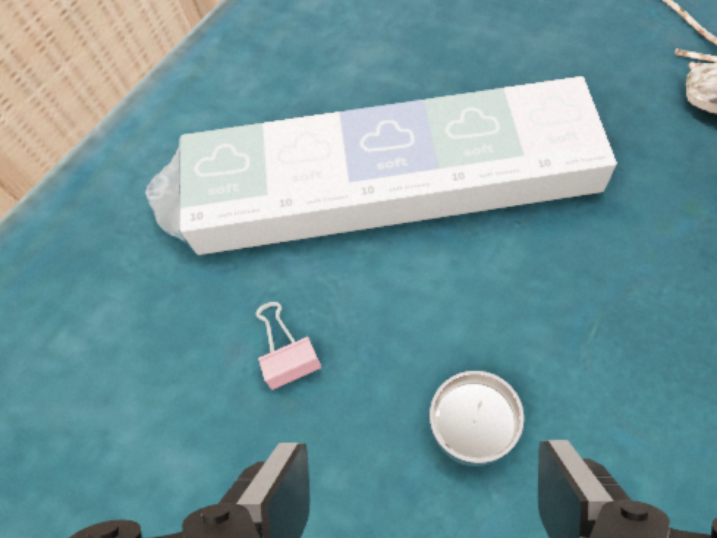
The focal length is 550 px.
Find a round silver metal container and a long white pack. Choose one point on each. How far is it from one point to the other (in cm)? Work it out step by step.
Round silver metal container: pixel (486, 406), depth: about 31.5 cm
Long white pack: pixel (271, 167), depth: about 35.9 cm
Gap in the image plane: about 20.0 cm
Depth gap = 35.9 - 31.5 = 4.4 cm
Straight-line distance = sqrt(gap in the image plane^2 + depth gap^2) = sqrt(20.0^2 + 4.4^2) = 20.5 cm
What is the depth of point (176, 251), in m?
0.37
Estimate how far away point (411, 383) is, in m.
0.33
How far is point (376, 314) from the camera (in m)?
0.35
